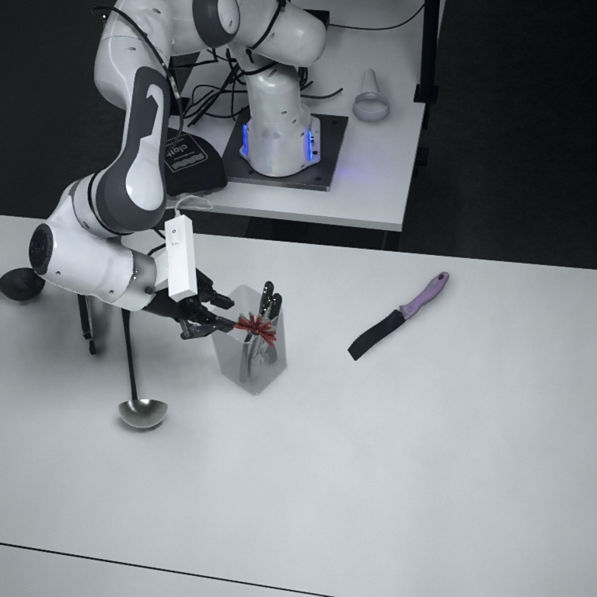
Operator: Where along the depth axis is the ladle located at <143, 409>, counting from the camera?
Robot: The ladle located at <143, 409> sits about 5.1 feet away.
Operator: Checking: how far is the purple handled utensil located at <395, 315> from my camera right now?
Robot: Close to 5.7 feet.
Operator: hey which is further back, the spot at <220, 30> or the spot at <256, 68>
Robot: The spot at <256, 68>, it's more distant.
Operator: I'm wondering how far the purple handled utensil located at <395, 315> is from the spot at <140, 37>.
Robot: About 2.4 feet, straight-line.
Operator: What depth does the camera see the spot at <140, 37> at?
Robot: 4.4 feet, roughly.
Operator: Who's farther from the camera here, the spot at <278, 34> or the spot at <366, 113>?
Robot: The spot at <366, 113> is farther.
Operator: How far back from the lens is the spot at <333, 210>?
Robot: The camera is 6.4 feet from the spot at <333, 210>.
